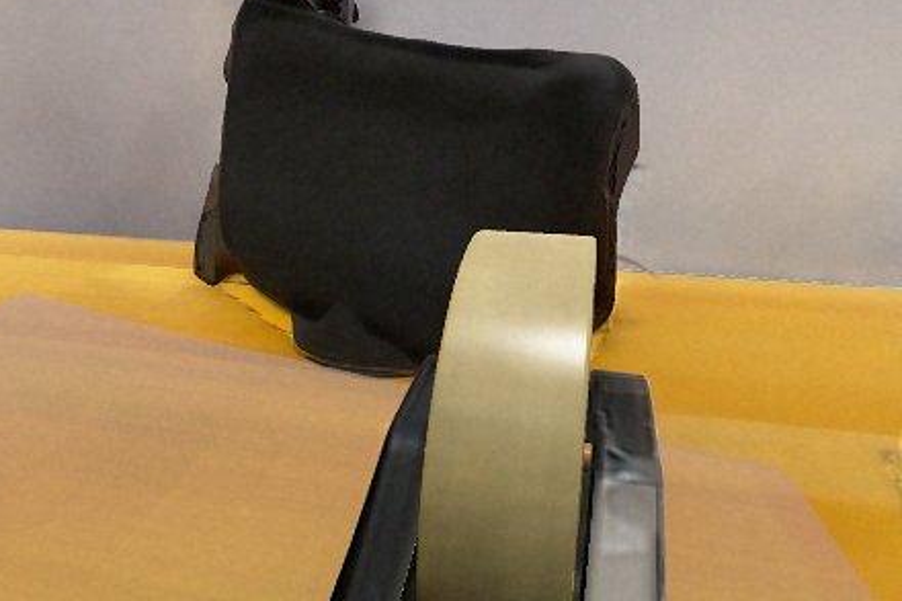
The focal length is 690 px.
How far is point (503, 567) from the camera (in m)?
0.10
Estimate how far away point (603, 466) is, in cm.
13.6
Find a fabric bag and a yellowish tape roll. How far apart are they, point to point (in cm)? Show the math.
Fabric bag: at (355, 234), depth ≈ 33.2 cm
Yellowish tape roll: at (540, 282), depth ≈ 11.9 cm
Gap in the image plane ≈ 4.3 cm
Depth gap = 33.2 - 11.9 = 21.3 cm
Straight-line distance = √(gap in the image plane² + depth gap²) = √(4.3² + 21.3²) = 21.7 cm
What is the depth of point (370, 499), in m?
0.14
